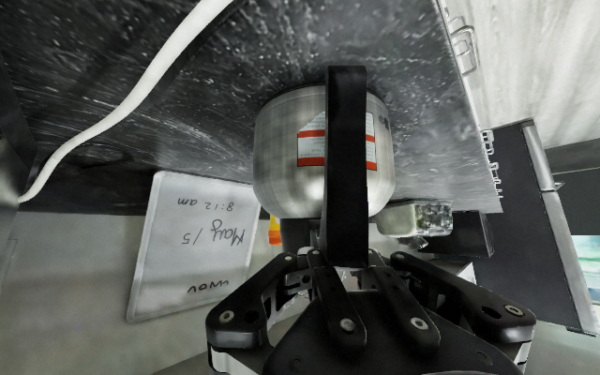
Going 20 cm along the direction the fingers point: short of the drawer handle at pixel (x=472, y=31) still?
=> no
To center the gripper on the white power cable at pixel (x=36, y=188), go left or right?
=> left
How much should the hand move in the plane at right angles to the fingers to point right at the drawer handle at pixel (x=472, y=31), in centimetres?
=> 20.9 cm right / 24.0 cm up
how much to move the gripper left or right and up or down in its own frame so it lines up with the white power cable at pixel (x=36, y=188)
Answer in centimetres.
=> 38.6 cm left / 3.0 cm up
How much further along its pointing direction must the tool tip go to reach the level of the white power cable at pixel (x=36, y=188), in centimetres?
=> 10.3 cm
